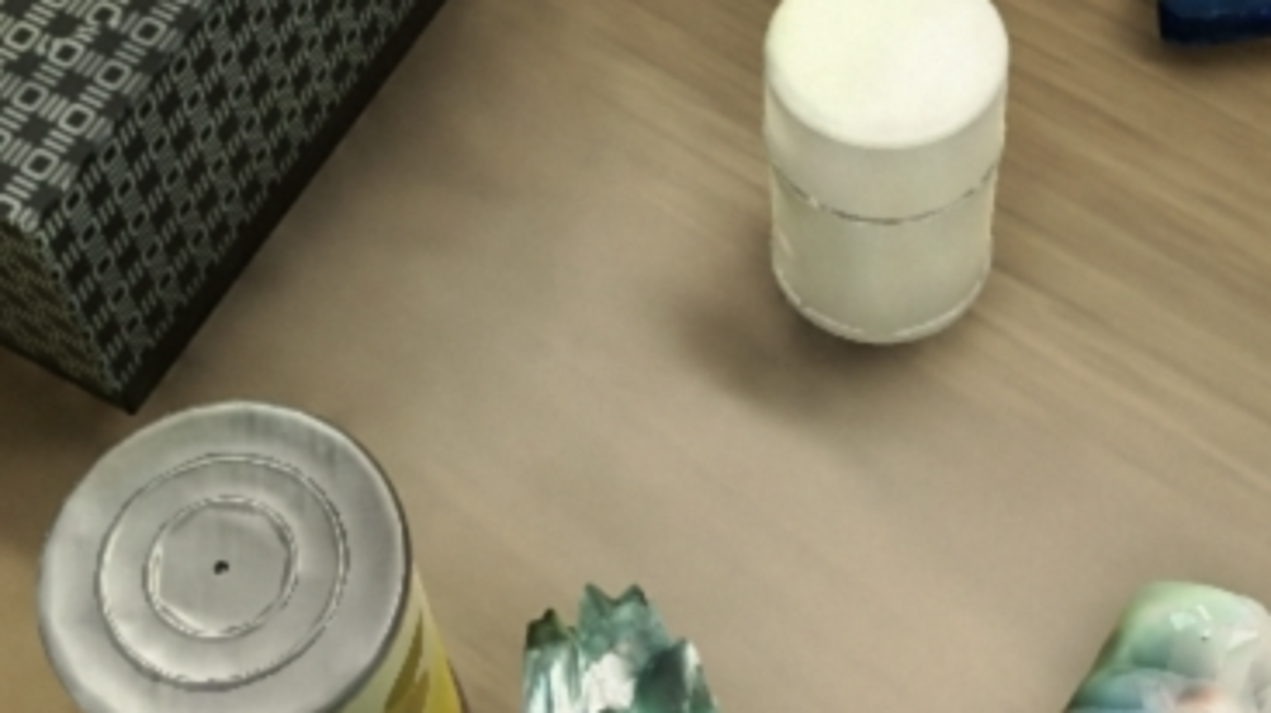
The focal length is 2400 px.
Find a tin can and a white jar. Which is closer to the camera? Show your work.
Tin can: at (174, 576), depth ≈ 28.9 cm
White jar: at (940, 250), depth ≈ 34.8 cm
Depths: 28.9 < 34.8
Answer: tin can
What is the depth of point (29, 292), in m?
0.35
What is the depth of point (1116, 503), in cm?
34.8
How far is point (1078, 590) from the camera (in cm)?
34.1
